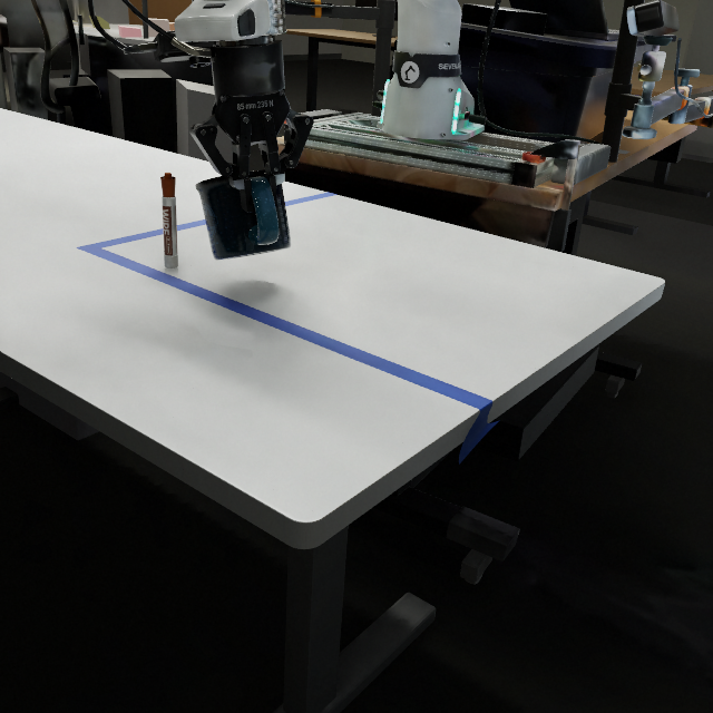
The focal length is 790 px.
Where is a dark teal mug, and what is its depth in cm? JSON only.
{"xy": [242, 232], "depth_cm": 91.0}
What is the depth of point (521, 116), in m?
1.59
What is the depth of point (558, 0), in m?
1.73
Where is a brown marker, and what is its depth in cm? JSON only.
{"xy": [169, 226], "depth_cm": 99.9}
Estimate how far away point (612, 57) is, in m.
1.49
